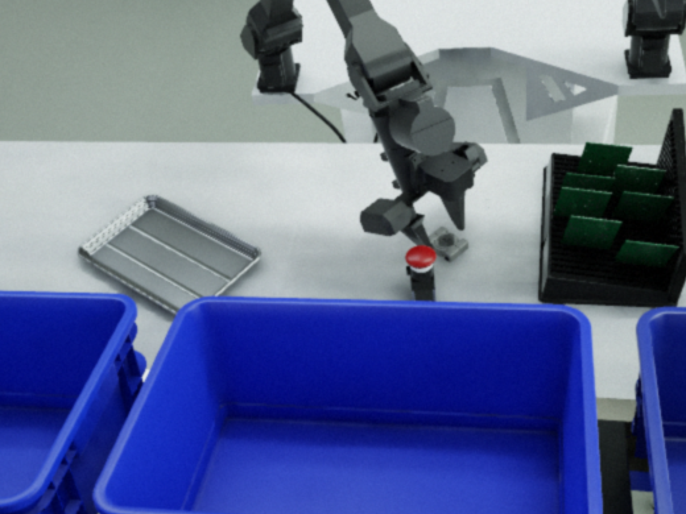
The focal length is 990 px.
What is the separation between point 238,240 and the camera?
53.04 inches

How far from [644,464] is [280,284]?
505 mm

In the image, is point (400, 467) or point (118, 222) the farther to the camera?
point (118, 222)

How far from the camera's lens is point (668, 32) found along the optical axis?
1.459 meters

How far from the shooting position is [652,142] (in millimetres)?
2741

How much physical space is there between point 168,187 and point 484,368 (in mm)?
641

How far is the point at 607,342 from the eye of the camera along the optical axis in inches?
45.83

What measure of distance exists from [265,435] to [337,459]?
90mm

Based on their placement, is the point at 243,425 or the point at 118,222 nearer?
the point at 243,425

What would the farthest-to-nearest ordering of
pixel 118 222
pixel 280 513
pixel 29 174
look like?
1. pixel 29 174
2. pixel 118 222
3. pixel 280 513

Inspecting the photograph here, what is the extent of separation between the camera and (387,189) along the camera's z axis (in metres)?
1.409

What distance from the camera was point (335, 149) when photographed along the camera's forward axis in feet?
4.881

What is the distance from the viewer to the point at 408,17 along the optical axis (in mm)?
1717

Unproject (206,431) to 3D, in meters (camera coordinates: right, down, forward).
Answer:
(-0.148, 0.189, 1.068)

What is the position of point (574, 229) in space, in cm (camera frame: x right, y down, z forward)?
(28.3, -3.3, 120.4)

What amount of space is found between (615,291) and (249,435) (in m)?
0.472

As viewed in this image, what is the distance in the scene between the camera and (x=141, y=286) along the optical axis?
132.1cm
